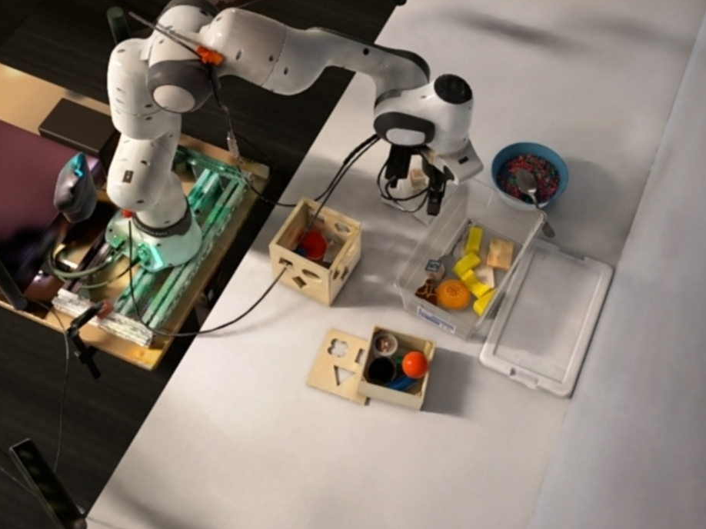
Q1. What is the distance between the flat plastic lid at (529,305) and the blue bowl at (496,164), measured point to point? Use a full sentence.
A1. In the real scene, the flat plastic lid at (529,305) and the blue bowl at (496,164) are separated by 1.2 feet, point to point.

Q2. Tell which is farther away: the point at (259,378) or the point at (655,52). Use a full sentence.
A2. Given the point at (259,378) and the point at (655,52), the farther one from the lens is the point at (655,52).

Q3. 13 feet: is the blue bowl at (496,164) farther than that from the camera?
A3. No

Q4. Looking at this photo, what's the depth of the flat plastic lid at (529,305)? Use a full sentence.
A4. The depth of the flat plastic lid at (529,305) is 6.1 feet.

Q5. For this image, determine the depth of the wooden lid at (322,367). Use a full sentence.
A5. The camera's distance to the wooden lid at (322,367) comes out to 5.9 feet.

